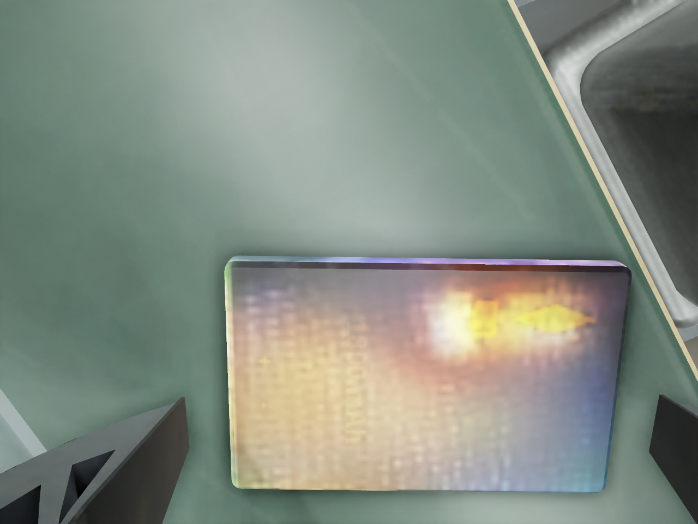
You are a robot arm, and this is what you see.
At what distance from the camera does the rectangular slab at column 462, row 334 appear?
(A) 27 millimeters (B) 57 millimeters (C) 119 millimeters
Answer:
C
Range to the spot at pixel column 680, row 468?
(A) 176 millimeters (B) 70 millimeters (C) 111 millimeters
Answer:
C
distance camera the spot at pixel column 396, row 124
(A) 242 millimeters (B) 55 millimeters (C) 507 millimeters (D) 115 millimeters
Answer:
D
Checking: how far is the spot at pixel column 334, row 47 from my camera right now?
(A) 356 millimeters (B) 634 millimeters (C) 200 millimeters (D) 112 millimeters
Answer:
D
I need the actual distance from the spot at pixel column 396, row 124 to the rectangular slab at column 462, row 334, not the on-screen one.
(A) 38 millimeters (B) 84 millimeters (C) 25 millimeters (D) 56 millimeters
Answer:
A
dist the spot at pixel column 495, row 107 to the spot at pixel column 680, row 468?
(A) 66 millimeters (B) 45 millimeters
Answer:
A
